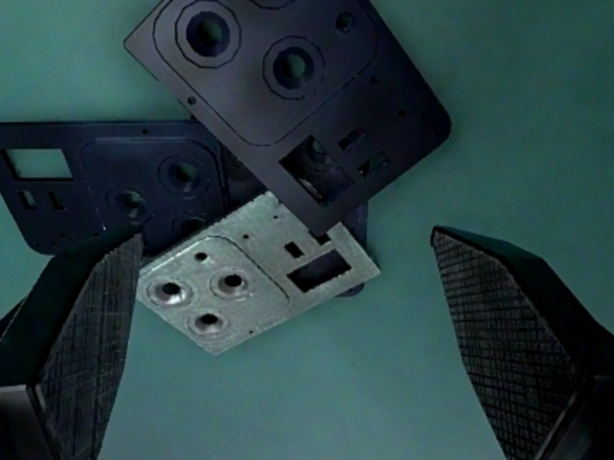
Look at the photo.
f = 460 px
The estimated depth of the dark plate at (257, 33) from the camera is 0.11 m.
With the surface at (580, 34) set to zero depth, the silver-grey metal plate at (259, 237) sits at 0.03 m.
Of the surface at (512, 322) and the surface at (569, 13), the one with the larger depth is the surface at (569, 13).
The vector from the surface at (569, 13) to the dark plate at (257, 33) has a length of 0.07 m.
The scene depth at the surface at (378, 303) is 0.18 m.
From the surface at (597, 163) to the surface at (175, 163) it is 0.12 m.
From the lens, the surface at (597, 163) is about 0.14 m away.
From where the picture was taken, the surface at (456, 200) is about 0.15 m away.
